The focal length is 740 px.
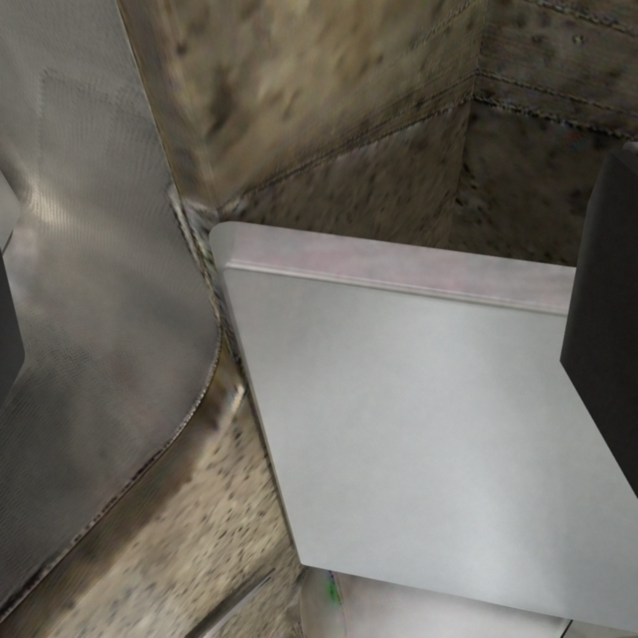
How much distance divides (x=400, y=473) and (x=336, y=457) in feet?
0.10

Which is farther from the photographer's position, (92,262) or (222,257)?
(92,262)

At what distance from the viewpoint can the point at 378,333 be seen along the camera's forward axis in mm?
229

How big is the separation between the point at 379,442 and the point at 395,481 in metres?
0.05

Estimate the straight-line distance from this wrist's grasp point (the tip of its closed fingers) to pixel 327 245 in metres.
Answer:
0.14

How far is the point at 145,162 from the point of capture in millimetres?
231

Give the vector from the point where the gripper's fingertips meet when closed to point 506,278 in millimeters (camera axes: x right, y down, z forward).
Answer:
(53, -5, 127)

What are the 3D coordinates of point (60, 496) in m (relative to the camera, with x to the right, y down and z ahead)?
(-0.107, 0.074, 0.308)

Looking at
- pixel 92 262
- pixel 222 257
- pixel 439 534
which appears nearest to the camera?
pixel 222 257

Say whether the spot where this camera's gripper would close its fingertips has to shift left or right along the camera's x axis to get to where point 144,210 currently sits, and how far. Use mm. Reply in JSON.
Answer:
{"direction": "left", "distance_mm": 58}

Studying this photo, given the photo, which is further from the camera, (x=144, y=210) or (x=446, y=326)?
(x=144, y=210)

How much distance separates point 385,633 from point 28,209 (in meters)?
0.36

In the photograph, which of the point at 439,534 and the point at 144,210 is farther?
the point at 439,534

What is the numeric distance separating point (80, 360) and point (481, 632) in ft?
1.05

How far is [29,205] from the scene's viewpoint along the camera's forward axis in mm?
322

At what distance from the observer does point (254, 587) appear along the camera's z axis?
0.46 m

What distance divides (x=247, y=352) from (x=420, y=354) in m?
0.06

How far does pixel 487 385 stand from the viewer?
0.806 feet

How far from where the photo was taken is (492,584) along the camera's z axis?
18.04 inches

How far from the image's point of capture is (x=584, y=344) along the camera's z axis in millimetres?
75

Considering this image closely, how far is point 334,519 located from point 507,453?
0.472 feet

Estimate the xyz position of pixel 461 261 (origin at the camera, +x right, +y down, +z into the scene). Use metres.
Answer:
(0.039, -0.016, 0.204)

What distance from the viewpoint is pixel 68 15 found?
193 mm

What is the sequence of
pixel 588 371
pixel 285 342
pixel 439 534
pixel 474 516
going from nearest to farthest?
pixel 588 371 < pixel 285 342 < pixel 474 516 < pixel 439 534

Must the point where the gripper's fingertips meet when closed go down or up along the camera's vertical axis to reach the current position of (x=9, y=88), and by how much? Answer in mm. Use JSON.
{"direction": "up", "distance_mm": 71}

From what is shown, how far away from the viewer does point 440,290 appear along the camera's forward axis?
204mm

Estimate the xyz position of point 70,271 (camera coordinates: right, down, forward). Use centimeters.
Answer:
(-11.3, -2.1, 33.7)
